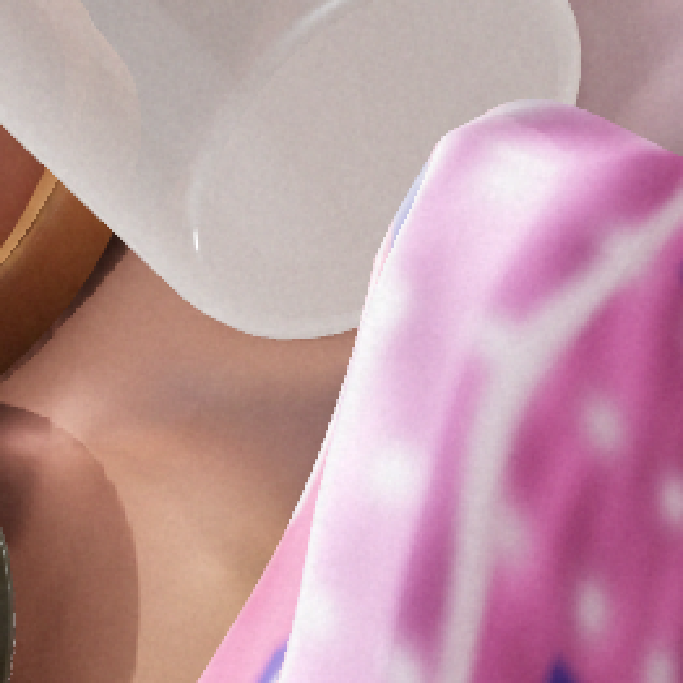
<question>What's the depth of the spot at pixel (x=666, y=632) in this frame? Use a full sentence.</question>
<answer>The spot at pixel (x=666, y=632) appears at a camera distance of 58.6 cm.</answer>
<question>How far from the camera would you say the spot at pixel (x=327, y=624) is? Use a full sentence.</question>
<answer>The estimated depth of the spot at pixel (x=327, y=624) from the camera is 53.7 cm.</answer>
<question>Is the separation between the pink plastic package at (x=509, y=671) and the camera under 100 cm? Write 1 for yes and 0 for no.</question>
<answer>1</answer>
<question>How far away from the viewer does the spot at pixel (x=426, y=220) sit? Tell me briefly.</question>
<answer>The depth at the spot at pixel (x=426, y=220) is 57.5 cm.</answer>
